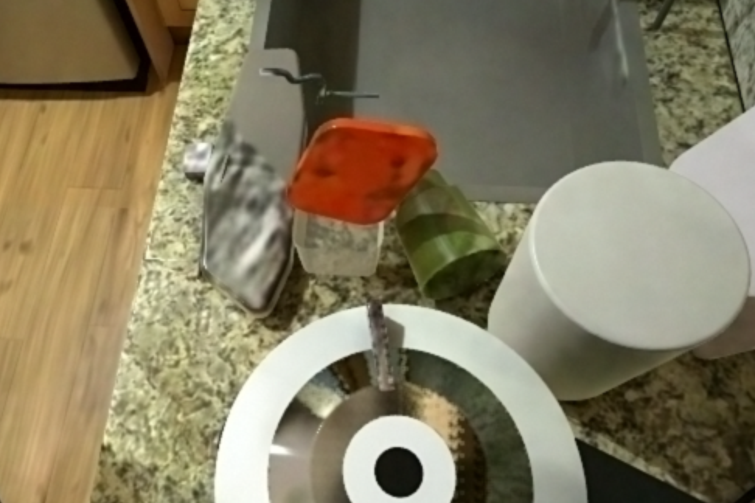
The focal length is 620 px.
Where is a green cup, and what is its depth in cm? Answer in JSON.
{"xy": [438, 242], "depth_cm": 52.0}
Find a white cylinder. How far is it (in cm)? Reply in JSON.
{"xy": [629, 227], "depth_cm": 39.4}
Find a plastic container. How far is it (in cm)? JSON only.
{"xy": [340, 213], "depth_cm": 53.6}
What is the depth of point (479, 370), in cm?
24.3
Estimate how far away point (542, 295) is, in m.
0.393
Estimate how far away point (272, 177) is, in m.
0.607
